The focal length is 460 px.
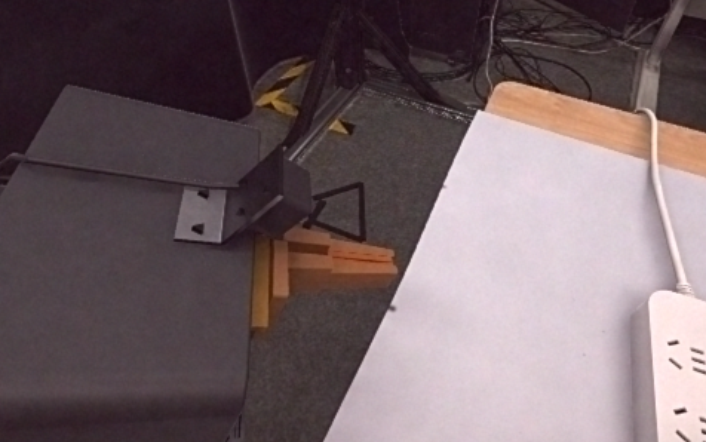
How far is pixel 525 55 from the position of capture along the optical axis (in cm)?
164.3

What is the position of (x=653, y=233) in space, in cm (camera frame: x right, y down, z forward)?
(26.3, 0.5, 37.8)

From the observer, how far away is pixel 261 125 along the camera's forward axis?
1470 mm

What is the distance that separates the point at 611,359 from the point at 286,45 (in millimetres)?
1532

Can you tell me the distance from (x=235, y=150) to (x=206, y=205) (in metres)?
0.040

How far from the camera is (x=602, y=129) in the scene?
0.482m

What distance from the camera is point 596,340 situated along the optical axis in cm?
33.1

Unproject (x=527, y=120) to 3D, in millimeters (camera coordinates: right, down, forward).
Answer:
(206, -123, 495)

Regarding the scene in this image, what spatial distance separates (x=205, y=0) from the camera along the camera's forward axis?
112.2 centimetres

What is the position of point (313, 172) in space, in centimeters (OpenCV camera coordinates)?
(-9.7, -16.8, 133.9)

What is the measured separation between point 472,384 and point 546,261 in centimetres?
11.8

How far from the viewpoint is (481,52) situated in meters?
1.579

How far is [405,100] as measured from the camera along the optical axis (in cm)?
146.8

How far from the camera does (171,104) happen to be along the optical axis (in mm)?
1276

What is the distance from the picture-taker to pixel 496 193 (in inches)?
16.21
